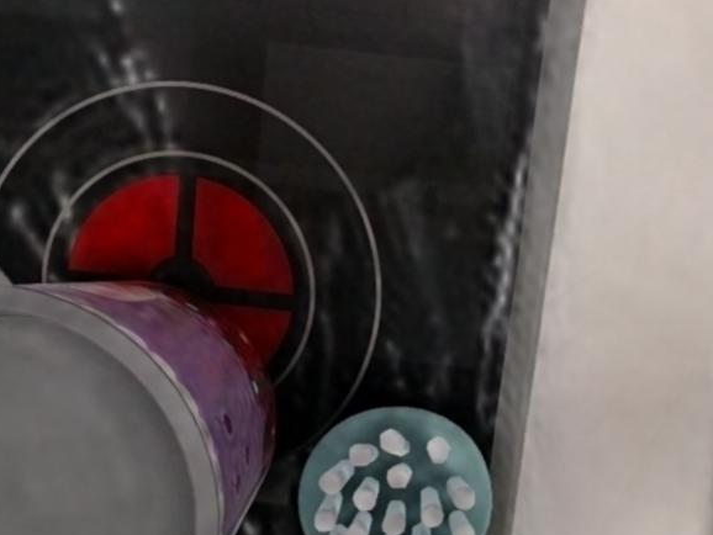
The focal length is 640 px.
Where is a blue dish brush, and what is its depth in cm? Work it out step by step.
Position in the image: (392, 508)
Edge pixels: (300, 525), (488, 525)
Size in the image = 488 - 300 = 188 px
True size ≈ 4.0 cm
Depth = focal length · true size / size in the image = 640 · 4.0 / 188 = 13.6 cm
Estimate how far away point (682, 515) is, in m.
0.153
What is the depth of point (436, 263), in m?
0.142
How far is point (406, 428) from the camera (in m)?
0.136
